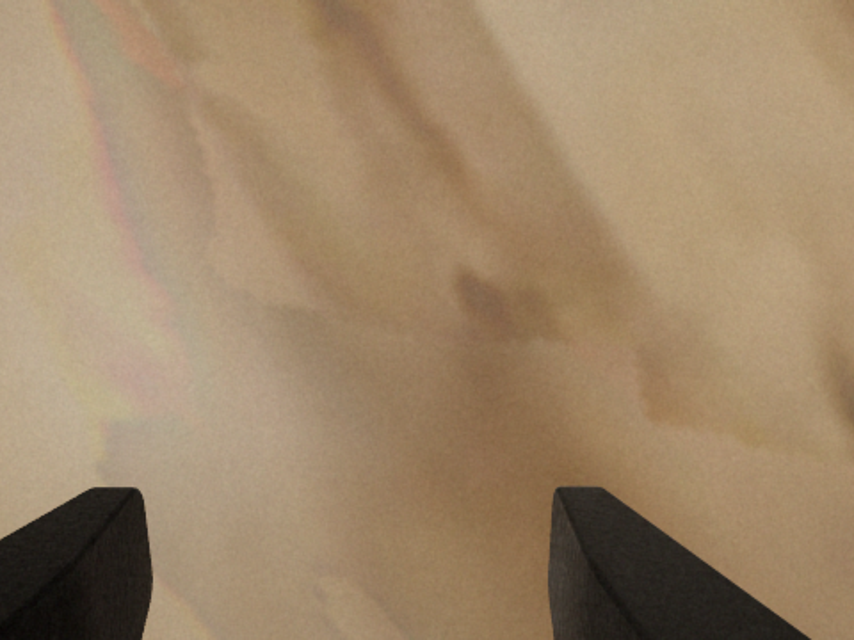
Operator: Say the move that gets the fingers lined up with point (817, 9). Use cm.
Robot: right by 6.6 cm, then up by 3.7 cm
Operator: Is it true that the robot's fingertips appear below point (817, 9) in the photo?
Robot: yes
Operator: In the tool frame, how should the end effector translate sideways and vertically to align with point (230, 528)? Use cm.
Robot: left by 2.3 cm, then down by 3.7 cm
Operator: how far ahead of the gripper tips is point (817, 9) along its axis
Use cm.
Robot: 8.6 cm
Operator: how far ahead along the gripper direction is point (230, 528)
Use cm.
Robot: 5.8 cm
